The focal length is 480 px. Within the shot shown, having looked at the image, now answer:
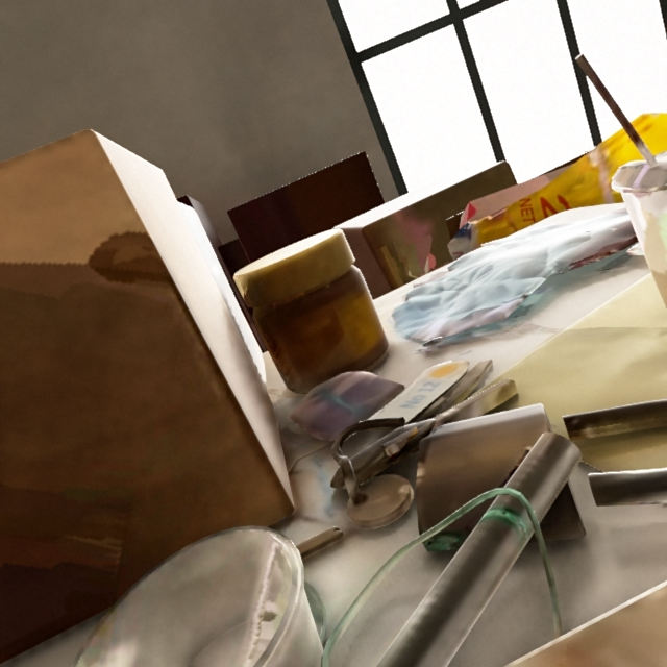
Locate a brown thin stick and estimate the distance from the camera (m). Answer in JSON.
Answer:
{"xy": [610, 102], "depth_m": 0.160}

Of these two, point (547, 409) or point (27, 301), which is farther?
point (547, 409)

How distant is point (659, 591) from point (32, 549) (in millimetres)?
183

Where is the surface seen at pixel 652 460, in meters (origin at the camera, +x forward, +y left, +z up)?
(0.134, -0.089, -0.035)

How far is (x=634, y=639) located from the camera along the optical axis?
90mm

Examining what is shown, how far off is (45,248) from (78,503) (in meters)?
0.09

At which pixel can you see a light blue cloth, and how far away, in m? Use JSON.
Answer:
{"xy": [483, 280], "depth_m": 0.319}

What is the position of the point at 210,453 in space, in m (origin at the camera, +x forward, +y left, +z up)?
(0.171, 0.044, -0.043)

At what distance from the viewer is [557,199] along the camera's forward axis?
1.843 feet

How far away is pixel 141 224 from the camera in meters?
0.15

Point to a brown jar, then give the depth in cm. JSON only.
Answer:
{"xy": [322, 319], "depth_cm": 27.1}

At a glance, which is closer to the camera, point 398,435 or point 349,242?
point 398,435

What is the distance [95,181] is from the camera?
0.485 ft

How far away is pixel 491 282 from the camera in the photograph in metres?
0.30

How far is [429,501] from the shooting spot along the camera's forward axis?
0.14 metres

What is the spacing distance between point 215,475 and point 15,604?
3.18 inches

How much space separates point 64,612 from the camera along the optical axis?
0.17 metres

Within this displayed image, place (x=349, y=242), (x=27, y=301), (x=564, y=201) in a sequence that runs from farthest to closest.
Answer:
(x=349, y=242)
(x=564, y=201)
(x=27, y=301)

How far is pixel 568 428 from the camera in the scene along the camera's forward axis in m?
0.15

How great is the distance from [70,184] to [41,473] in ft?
0.31
